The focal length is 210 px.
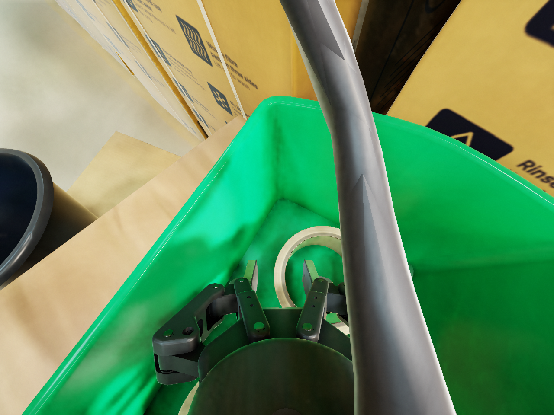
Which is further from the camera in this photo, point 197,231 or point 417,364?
point 197,231

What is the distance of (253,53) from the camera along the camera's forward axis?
242mm

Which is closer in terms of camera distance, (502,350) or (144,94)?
(502,350)

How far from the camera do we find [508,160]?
164 millimetres

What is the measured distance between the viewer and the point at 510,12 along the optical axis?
0.379 feet

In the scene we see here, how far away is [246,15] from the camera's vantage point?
0.674ft

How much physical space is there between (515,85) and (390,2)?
0.220 meters

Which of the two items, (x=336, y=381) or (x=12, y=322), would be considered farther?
(x=12, y=322)

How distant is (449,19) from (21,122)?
196.3cm

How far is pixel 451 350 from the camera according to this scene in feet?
0.520

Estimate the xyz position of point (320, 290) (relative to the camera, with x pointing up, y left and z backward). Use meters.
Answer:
(-0.060, -0.032, -0.150)

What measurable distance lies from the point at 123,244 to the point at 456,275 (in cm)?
36.0

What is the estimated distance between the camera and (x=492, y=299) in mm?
151

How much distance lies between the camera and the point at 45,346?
0.729 ft

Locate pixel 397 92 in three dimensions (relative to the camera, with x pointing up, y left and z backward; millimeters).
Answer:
(337, -351, -610)

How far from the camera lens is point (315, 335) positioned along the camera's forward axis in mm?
105

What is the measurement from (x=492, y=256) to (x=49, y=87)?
211.4 centimetres

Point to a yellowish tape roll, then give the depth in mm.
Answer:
[305, 237], 206 mm
